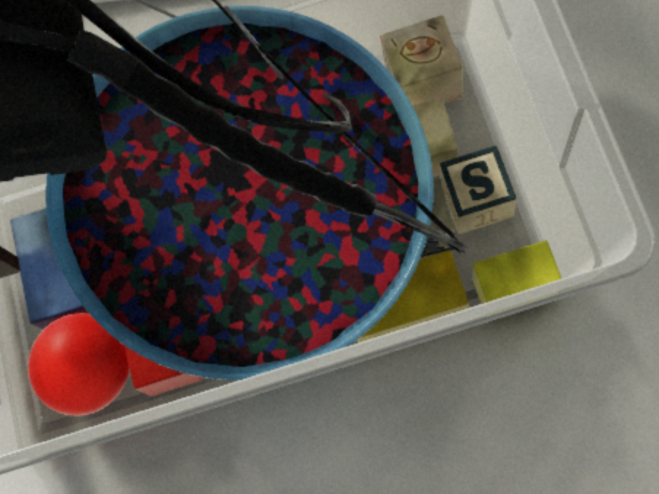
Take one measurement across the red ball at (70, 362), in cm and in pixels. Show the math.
Physical size ≈ 4.8 cm
Edges: (39, 334), (112, 400)
Apparent size = sqrt((112 - 39)^2 + (400 - 334)^2) = 98 px
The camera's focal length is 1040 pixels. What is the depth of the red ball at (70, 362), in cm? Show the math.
Distance = focal length * physical size / apparent size = 1040 * 4.8 / 98 = 50.9 cm
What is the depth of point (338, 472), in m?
0.507
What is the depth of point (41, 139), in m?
0.294
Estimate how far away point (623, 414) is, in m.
0.500
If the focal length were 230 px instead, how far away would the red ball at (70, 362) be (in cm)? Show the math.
Distance = focal length * physical size / apparent size = 230 * 4.8 / 98 = 11.3 cm
